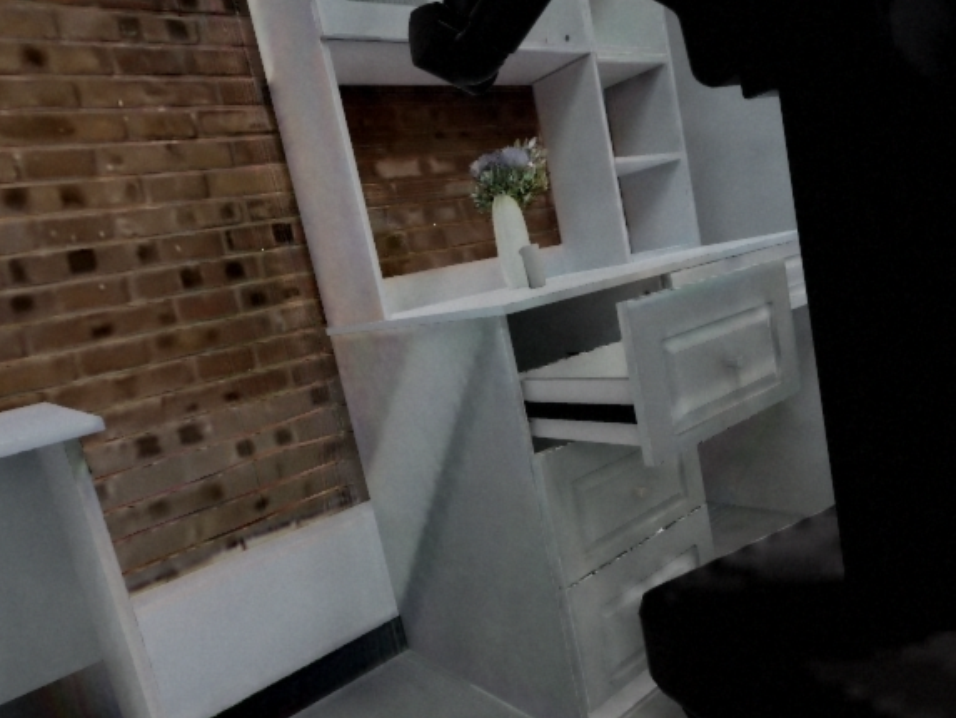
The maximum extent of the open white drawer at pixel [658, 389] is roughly 17.6 inches.
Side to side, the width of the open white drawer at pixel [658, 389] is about 8.8 inches.
